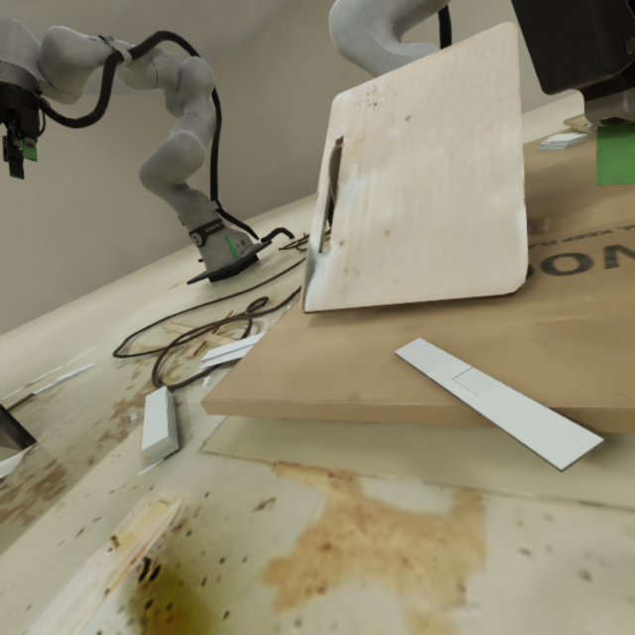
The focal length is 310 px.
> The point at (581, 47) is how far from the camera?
10.6 cm
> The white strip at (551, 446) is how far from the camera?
14.4 cm
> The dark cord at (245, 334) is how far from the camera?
49.2 cm
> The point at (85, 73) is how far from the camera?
74.4 cm
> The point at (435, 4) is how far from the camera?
54.3 cm
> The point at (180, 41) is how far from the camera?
98.6 cm
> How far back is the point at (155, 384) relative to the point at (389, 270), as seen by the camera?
15.8 cm
